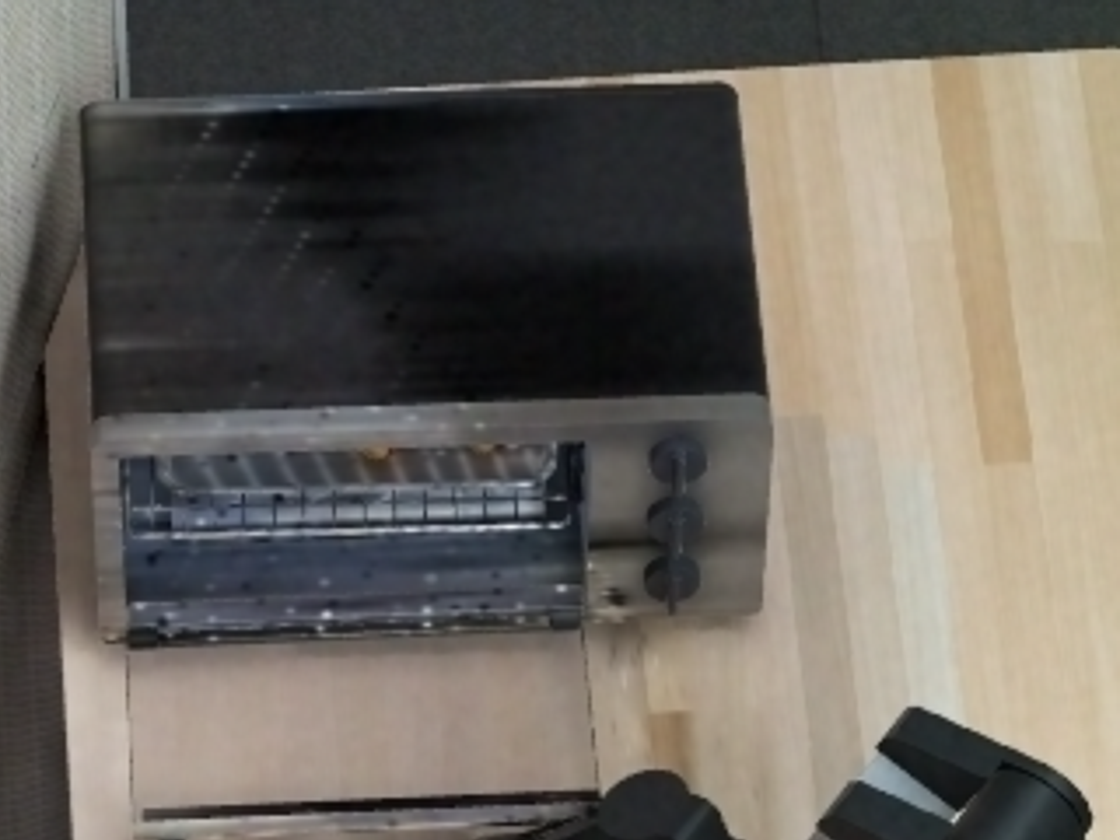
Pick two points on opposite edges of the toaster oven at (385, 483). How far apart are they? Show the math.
True size ≈ 41.8 cm
Opposite edges: (91, 495), (769, 469)
Size in the image = √((769 - 91)² + (495 - 469)²) = 678 px
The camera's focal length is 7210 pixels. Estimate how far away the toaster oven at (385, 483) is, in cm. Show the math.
Distance from the camera = focal length × true size / size in the image = 7210 × 41.8 / 678 = 444.5 cm
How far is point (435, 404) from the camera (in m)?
4.402
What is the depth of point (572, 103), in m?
4.531
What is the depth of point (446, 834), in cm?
448.3
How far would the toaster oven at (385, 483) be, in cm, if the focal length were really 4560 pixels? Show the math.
Distance from the camera = focal length × true size / size in the image = 4560 × 41.8 / 678 = 281.1 cm
